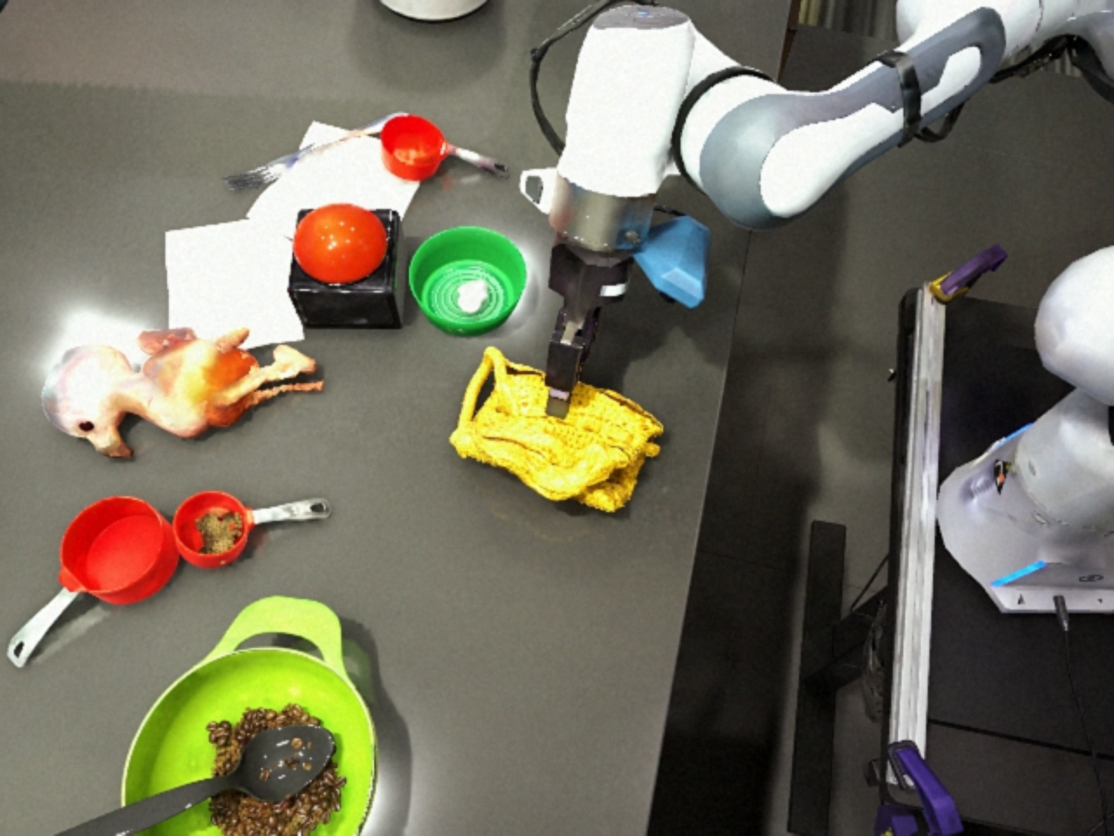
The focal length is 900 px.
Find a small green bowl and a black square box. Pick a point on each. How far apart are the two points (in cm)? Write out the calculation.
Small green bowl: at (441, 307), depth ≈ 94.9 cm
Black square box: at (362, 249), depth ≈ 85.8 cm
Difference across the image ≈ 7.7 cm
Depth difference = 94.9 - 85.8 = 9.1 cm
Distance = √(difference across the image² + depth difference²) = √(7.7² + 9.1²) = 11.9 cm
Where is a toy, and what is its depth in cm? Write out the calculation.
Position in the image: (87, 401)
Edge pixels: (169, 329), (192, 438)
Size in the image = √((192 - 169)² + (438 - 329)²) = 111 px
Actual size ≈ 10.8 cm
Distance from the camera = focal length × actual size / size in the image = 900 × 10.8 / 111 = 87.6 cm
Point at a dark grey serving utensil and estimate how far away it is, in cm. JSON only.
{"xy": [136, 817], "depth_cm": 65.0}
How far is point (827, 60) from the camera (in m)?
2.400
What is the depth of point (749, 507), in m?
1.843
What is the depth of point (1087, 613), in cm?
90.5
